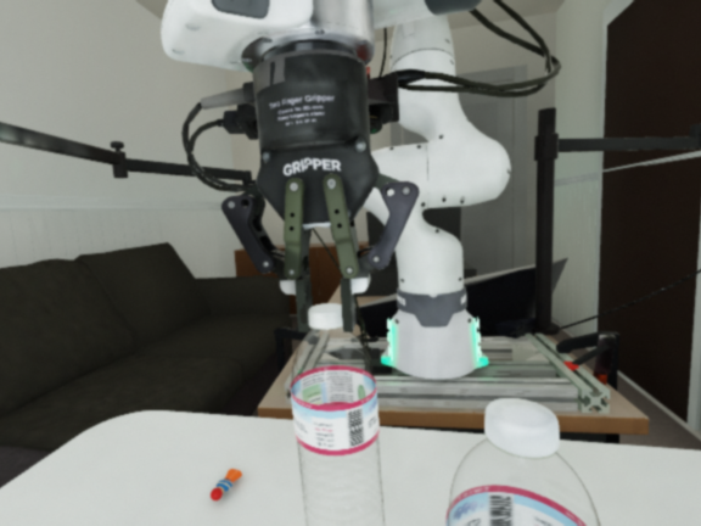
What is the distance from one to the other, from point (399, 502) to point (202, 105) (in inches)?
15.61

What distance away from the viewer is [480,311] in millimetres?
880

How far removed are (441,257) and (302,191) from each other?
42.0cm

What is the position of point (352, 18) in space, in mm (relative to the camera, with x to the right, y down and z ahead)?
(0, -138, 215)

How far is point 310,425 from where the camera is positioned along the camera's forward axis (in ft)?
0.849

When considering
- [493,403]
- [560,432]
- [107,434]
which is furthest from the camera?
[560,432]

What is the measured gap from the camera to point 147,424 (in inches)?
20.63

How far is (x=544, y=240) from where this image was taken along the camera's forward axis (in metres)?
0.834

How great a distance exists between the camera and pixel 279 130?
224mm

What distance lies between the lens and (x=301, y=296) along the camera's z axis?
26.3 cm

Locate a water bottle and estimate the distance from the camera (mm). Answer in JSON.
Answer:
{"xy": [331, 460], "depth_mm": 261}

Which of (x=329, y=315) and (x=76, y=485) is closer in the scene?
(x=329, y=315)

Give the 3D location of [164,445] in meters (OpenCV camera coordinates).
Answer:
(-0.243, 0.237, 0.474)

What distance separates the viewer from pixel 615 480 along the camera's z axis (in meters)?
0.409

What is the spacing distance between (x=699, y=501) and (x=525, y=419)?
0.367 metres

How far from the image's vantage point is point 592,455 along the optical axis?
447 mm

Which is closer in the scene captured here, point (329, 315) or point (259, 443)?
point (329, 315)

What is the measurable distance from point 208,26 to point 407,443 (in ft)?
1.532
